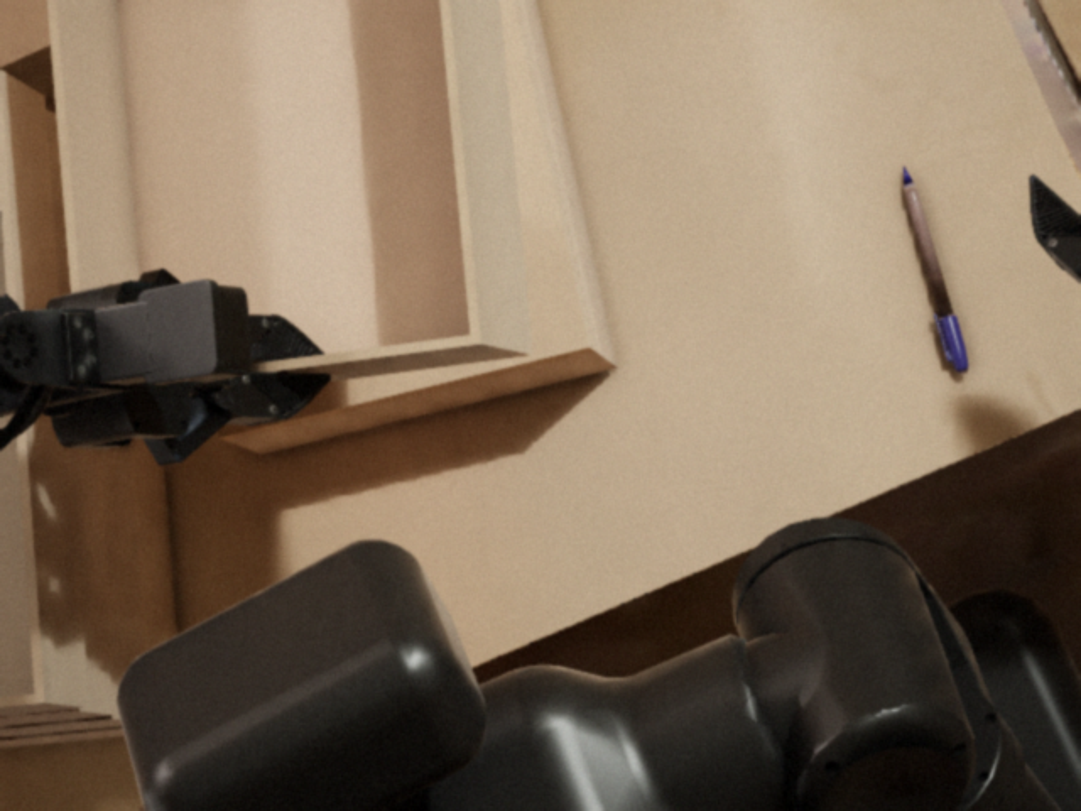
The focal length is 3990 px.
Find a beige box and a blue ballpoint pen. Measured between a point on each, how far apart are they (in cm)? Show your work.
Beige box: at (549, 370), depth ≈ 243.2 cm
Blue ballpoint pen: at (953, 335), depth ≈ 242.9 cm
Difference across the image ≈ 24.7 cm
Depth difference = 243.2 - 242.9 = 0.3 cm
Distance = sqrt(difference across the image^2 + depth difference^2) = sqrt(24.7^2 + 0.3^2) = 24.7 cm
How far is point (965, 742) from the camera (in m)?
1.768
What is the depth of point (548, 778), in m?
1.767
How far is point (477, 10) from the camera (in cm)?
214.4
